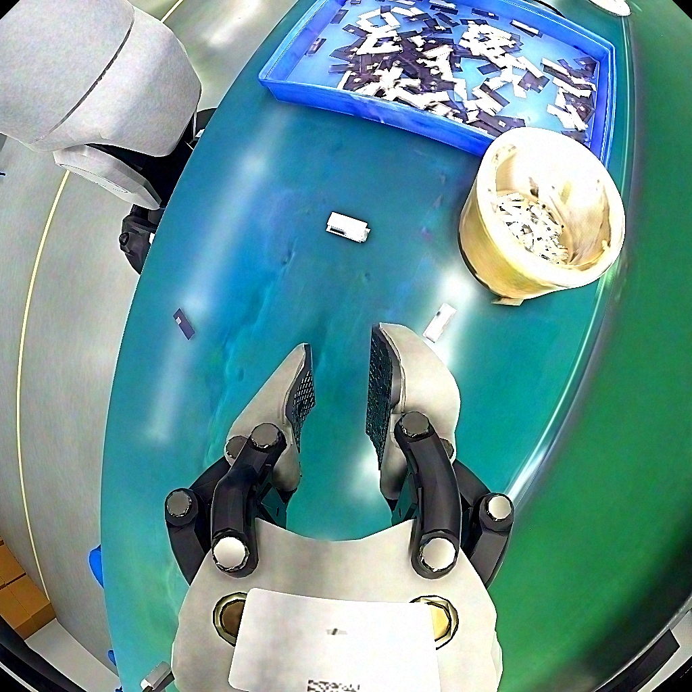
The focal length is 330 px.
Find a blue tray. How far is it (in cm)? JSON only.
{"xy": [286, 69], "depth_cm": 26.1}
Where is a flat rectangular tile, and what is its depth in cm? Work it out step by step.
Pixel: (442, 322)
Edges: (428, 339), (450, 306)
Apparent size = √((450 − 428)² + (339 − 306)²) = 40 px
Physical size ≈ 3.3 cm
Distance = focal length × physical size ÷ apparent size = 330 × 3.3 ÷ 40 = 27.2 cm
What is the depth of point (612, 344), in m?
0.262
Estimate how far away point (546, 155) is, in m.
0.171
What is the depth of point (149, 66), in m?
0.231
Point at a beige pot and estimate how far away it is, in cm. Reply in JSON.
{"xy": [484, 250], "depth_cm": 19.8}
